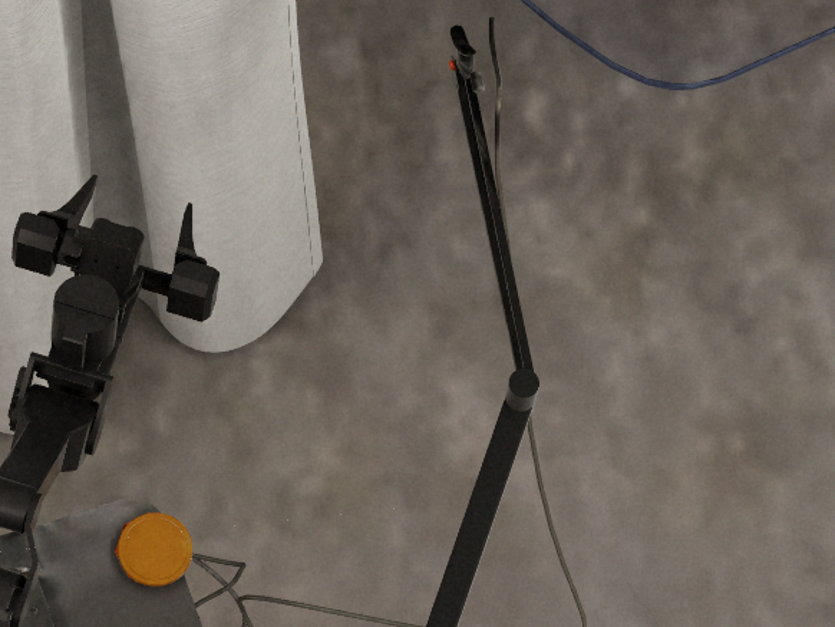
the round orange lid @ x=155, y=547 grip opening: 0.07 m
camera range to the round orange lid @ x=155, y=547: 4.02 m
